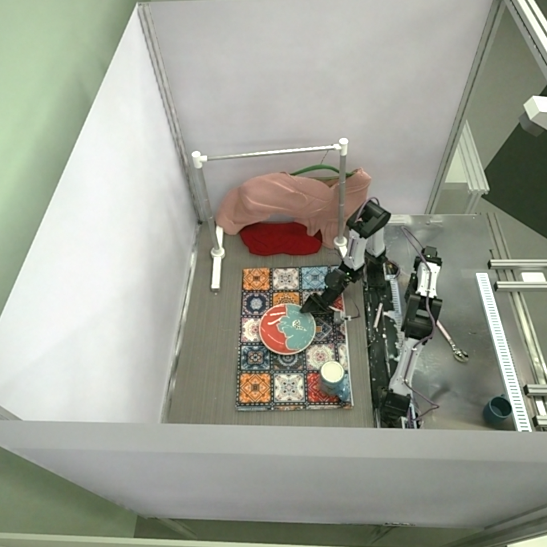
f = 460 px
measured distance the blue mug at <330, 380> to the pink garment at <239, 205> - 0.83 m
the spot at <49, 349> z-depth - 0.90 m
the red cloth at <293, 240> distance to camera - 1.98 m
the pink garment at <239, 205> z distance from camera - 1.94 m
camera range to the blue mug at <330, 380> - 1.52 m
